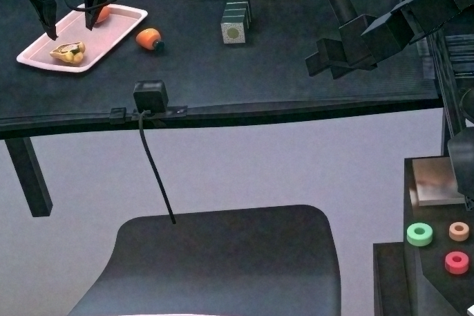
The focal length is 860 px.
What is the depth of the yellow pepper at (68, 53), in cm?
151.2
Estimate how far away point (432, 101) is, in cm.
128.4
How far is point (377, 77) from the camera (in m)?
1.32
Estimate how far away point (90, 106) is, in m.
1.36
